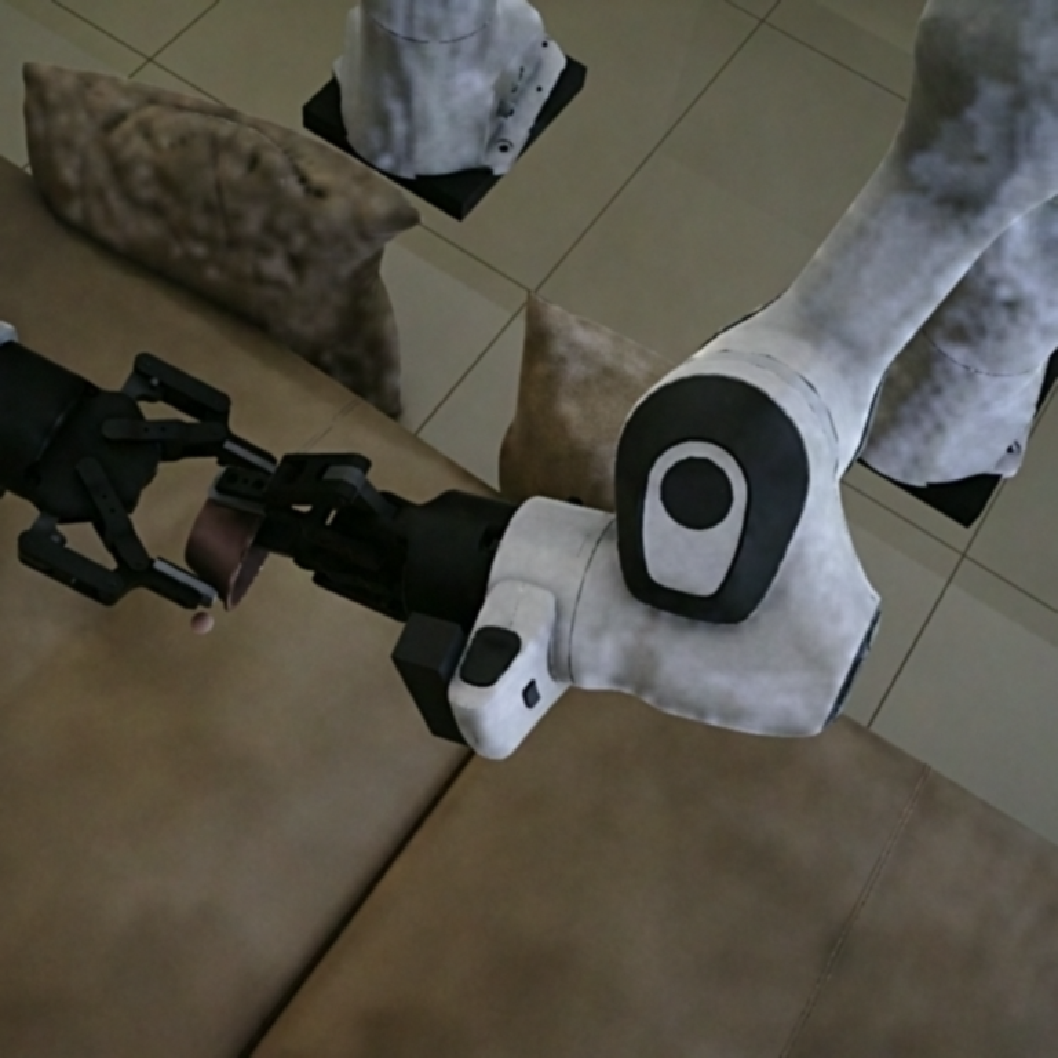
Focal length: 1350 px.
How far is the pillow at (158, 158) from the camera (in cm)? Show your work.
True span ≈ 35.5 cm
Edge pixels: (23, 77), (389, 298)
Span in pixels = √((389 - 23)² + (298 - 77)²) = 428 px
Distance from the camera = focal length × true span / span in pixels = 1350 × 35.5 / 428 = 112.0 cm
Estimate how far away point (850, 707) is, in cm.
146.6
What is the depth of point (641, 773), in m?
0.997
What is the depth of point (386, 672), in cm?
102.5
